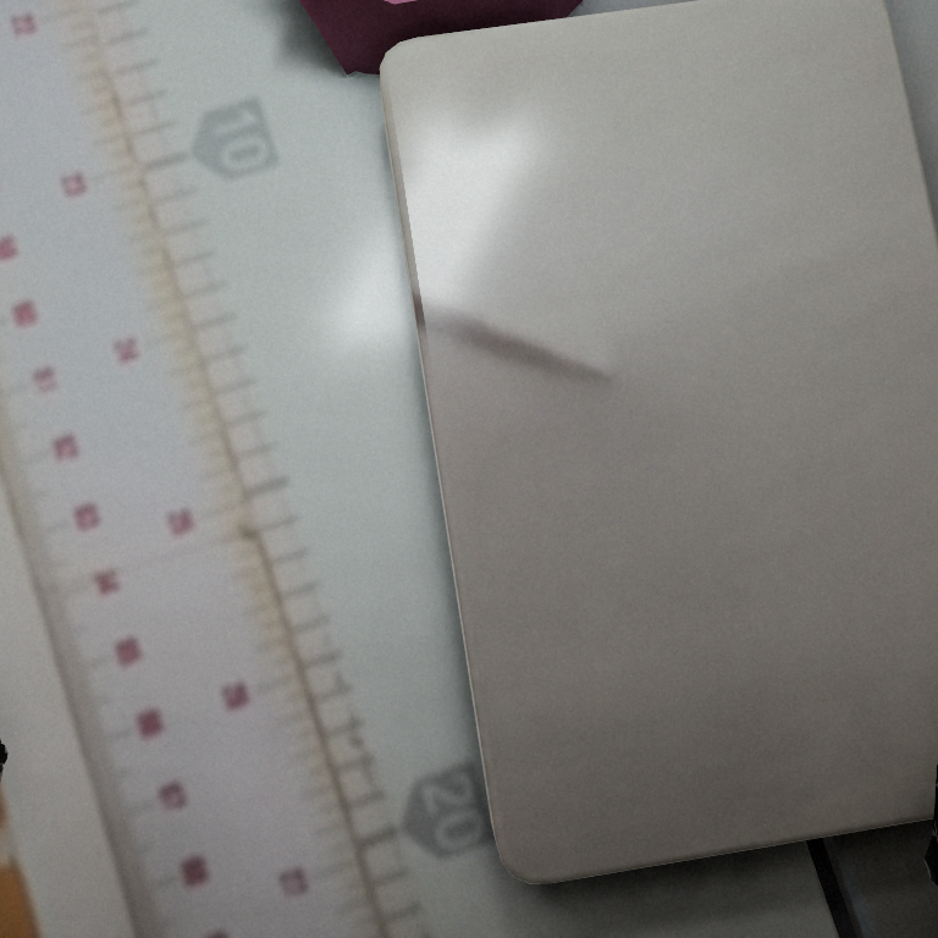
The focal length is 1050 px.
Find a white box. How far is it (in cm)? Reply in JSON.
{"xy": [657, 437], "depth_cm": 13.4}
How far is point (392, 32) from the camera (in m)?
0.14
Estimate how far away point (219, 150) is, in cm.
15.1
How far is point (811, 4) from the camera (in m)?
0.14
